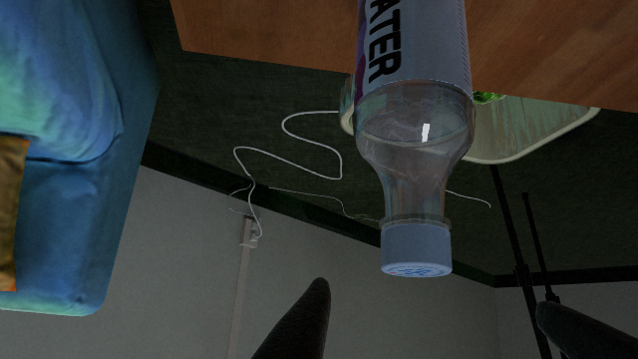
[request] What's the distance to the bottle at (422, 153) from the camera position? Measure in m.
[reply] 0.19 m
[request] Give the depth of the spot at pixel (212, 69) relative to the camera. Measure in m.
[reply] 1.12 m
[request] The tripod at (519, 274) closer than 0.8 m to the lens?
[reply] nope
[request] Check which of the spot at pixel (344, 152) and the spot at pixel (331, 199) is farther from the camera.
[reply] the spot at pixel (331, 199)
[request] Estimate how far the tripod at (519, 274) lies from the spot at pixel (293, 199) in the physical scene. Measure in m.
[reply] 1.19 m
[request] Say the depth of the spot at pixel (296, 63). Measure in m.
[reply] 0.37 m
